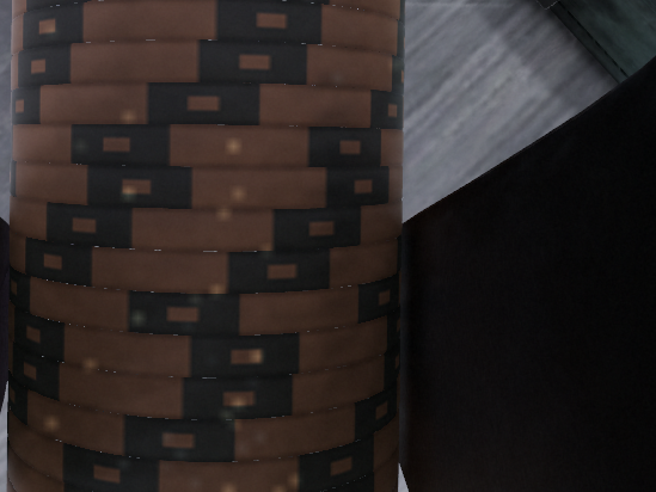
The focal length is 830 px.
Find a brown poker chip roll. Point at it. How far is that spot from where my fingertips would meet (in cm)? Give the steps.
Where the fingertips would meet: pixel (205, 217), depth ≈ 9.2 cm
Brown poker chip roll: pixel (146, 44), depth ≈ 6.6 cm
Forward = object depth - fingertip depth = 6.6 - 9.2 = -2.6 cm
Right of the fingertips ≈ -0.5 cm
Down from the fingertips ≈ -1.6 cm
Total distance = sqrt(forward^2 + right^2 + down^2) = sqrt((-2.6)^2 + (-0.5)^2 + (-1.6)^2) = 3.1 cm
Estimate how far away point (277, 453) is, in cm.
6.6
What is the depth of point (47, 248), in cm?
7.1
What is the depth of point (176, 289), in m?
0.065
